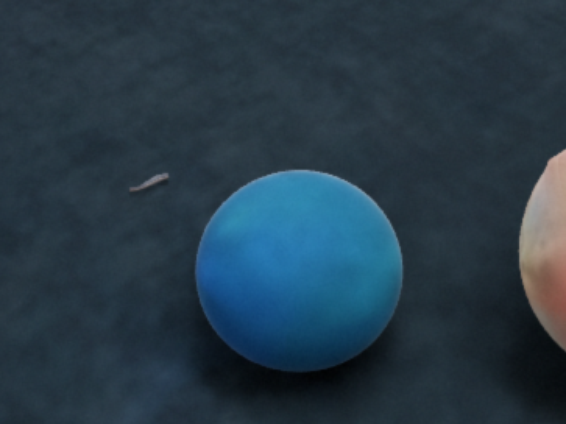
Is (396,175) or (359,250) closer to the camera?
(359,250)

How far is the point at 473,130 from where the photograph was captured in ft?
1.474

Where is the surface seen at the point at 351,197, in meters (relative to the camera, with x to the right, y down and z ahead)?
(0.016, -0.004, 0.371)

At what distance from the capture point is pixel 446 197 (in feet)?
1.410

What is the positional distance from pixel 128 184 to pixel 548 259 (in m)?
0.142

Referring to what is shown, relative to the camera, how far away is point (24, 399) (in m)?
0.388

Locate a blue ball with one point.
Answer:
(312,295)

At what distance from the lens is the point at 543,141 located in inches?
17.45

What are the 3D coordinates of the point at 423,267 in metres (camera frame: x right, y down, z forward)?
(0.037, 0.015, 0.411)

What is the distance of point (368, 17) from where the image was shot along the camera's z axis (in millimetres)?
493

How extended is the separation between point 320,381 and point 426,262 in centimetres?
4.8

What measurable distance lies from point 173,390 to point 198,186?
0.076 meters

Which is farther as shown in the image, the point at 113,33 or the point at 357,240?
the point at 113,33

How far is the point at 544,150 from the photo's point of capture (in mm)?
440

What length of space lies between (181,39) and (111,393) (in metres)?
0.146

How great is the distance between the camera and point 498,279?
40.5cm

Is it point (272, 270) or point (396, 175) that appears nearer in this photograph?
point (272, 270)

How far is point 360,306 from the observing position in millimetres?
363
